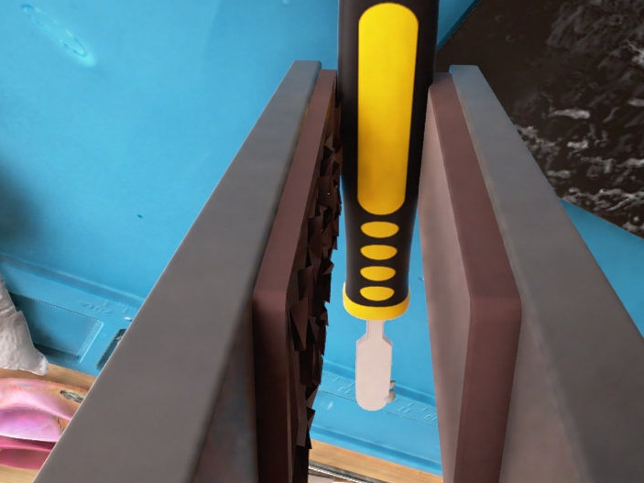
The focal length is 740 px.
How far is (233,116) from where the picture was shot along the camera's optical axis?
14.0 cm

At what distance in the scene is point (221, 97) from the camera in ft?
0.448

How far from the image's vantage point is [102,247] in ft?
0.574

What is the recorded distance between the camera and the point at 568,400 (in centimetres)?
3.4

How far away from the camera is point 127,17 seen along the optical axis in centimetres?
12.5

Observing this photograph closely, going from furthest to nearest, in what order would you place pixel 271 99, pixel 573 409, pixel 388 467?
pixel 388 467
pixel 271 99
pixel 573 409

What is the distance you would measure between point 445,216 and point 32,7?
0.309 ft

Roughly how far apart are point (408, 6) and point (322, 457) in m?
0.216

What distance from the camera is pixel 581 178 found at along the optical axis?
0.454 feet

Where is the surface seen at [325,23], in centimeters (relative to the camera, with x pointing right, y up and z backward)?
(0.1, 3.6, -12.2)

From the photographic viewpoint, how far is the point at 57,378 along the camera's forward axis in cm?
23.3

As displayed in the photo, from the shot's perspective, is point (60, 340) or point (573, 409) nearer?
point (573, 409)

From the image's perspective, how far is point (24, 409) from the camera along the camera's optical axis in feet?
0.739

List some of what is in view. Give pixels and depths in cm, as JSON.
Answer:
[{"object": "yellow handled screwdriver", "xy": [346, 473], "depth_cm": 25.8}, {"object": "yellow-black handled scraper", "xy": [370, 27], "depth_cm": 7.7}]

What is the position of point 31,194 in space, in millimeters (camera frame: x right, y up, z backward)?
(-62, 10, -162)

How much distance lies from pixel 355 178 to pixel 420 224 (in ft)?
0.035

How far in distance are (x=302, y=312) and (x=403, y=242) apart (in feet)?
0.195

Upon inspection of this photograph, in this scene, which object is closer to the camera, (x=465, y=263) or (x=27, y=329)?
(x=465, y=263)
